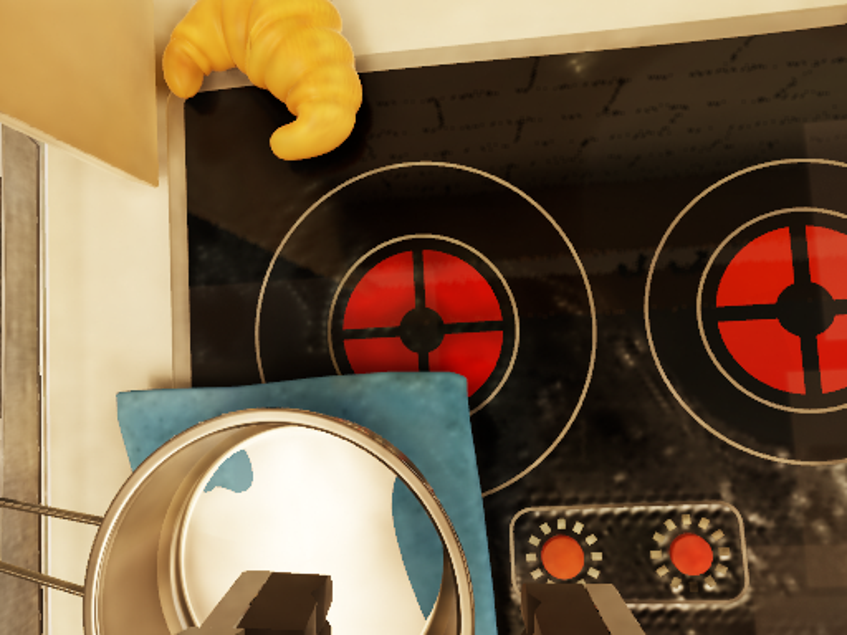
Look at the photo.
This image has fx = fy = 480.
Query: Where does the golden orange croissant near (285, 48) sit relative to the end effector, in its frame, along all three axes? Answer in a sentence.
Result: It's 4.2 cm left, 12.8 cm up and 5.3 cm forward.
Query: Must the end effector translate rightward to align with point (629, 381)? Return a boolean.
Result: true
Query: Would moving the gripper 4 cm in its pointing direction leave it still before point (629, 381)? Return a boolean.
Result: true
